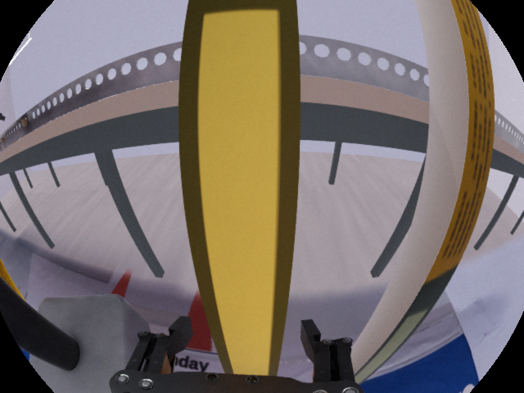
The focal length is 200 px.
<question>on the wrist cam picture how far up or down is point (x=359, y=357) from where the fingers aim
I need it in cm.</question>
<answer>down by 12.3 cm</answer>
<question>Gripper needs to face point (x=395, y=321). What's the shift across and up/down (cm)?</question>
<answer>right by 14.3 cm; down by 3.4 cm</answer>
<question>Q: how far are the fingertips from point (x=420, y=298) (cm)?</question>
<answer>15.3 cm</answer>
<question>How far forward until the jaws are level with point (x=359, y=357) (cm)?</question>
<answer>9.2 cm</answer>
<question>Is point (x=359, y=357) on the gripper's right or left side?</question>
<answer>right</answer>
